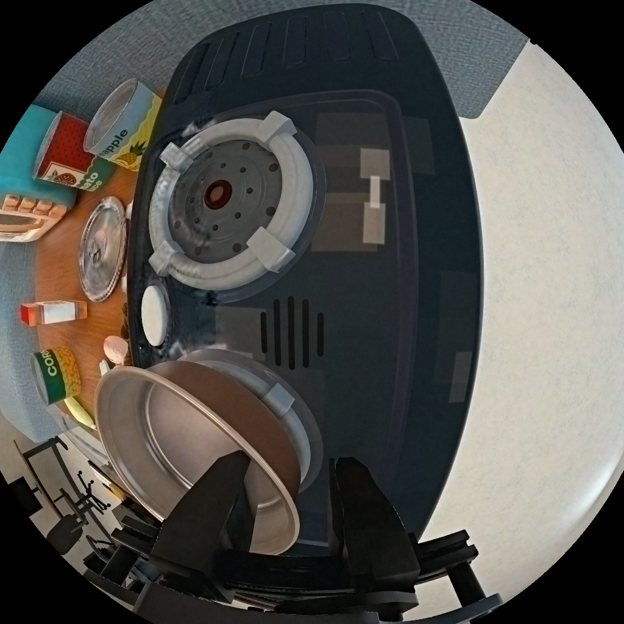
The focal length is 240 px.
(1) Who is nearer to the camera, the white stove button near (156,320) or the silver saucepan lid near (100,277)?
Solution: The white stove button is nearer the lens.
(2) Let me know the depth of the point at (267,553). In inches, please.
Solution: I'd estimate 2.4 inches.
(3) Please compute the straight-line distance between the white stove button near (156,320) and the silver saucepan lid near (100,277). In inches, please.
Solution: Somewhere around 5.6 inches.
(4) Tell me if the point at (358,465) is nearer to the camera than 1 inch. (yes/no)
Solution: No.
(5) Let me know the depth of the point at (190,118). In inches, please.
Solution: Roughly 3.5 inches from the viewpoint.
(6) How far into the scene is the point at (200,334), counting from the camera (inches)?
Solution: 3.9 inches, roughly.
